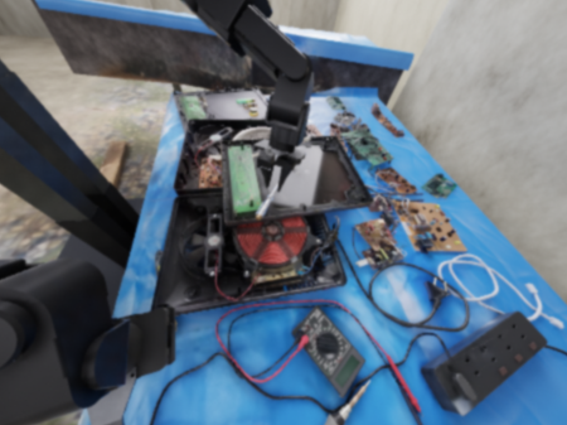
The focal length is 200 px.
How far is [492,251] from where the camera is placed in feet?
1.767

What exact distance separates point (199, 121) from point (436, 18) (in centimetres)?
189.1

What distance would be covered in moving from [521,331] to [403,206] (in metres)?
0.355

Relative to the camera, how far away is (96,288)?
18.7cm

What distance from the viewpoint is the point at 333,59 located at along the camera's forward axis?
103.1cm

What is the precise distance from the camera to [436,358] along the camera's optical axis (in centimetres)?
38.0

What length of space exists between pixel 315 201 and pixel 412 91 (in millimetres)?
1125

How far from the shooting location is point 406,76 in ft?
5.333

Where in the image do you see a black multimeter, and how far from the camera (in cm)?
(335, 362), 35.3 cm

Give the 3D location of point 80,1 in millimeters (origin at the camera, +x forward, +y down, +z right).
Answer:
(773, -812, -775)

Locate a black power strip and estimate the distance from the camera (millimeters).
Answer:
[470, 380], 338 millimeters

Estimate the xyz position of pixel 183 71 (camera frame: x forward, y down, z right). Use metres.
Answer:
(0.992, -0.711, -0.493)

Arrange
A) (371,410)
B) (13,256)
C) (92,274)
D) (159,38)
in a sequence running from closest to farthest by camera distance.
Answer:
(92,274) < (371,410) < (159,38) < (13,256)

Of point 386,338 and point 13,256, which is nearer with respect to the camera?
point 386,338

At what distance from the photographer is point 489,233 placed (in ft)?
1.885

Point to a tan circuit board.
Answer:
(432, 231)

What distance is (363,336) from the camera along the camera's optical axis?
1.315 feet

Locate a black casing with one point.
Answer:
(340,188)

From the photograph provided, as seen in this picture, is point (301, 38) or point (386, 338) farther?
point (301, 38)

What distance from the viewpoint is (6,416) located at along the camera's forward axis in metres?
0.145

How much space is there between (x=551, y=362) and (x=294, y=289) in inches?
21.95
